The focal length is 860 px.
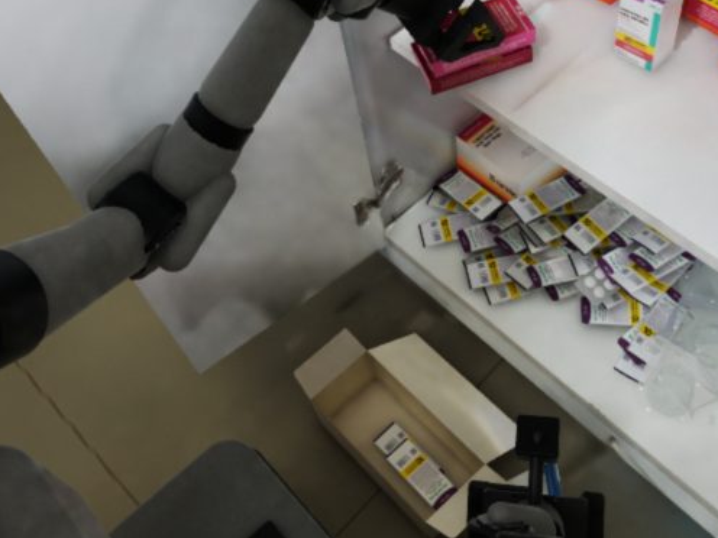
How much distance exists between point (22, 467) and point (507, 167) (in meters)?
0.791

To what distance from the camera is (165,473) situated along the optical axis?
49.11 inches

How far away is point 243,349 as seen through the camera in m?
1.337

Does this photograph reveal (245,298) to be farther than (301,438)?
No

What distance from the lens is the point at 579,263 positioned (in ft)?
3.676

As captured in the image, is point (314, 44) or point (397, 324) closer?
point (314, 44)

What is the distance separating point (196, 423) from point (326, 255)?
333 mm

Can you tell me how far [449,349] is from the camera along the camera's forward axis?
4.211ft

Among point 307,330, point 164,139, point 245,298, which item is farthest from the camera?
point 307,330

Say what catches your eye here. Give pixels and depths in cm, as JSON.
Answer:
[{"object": "loose blister pack", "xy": [600, 285], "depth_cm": 110.0}, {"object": "beige cardboard box", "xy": [338, 381], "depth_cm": 119.9}]

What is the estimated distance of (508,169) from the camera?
1.172 metres

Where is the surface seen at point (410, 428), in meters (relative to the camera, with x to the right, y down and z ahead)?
(0.073, 0.226, 1.225)

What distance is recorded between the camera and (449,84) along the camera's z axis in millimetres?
927

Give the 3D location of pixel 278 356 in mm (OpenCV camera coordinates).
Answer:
(-123, 134, 1321)

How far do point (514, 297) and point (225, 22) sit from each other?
0.546 m

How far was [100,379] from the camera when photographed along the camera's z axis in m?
1.347

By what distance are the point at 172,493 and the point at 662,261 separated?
661 millimetres

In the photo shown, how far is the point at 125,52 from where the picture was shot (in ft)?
2.519
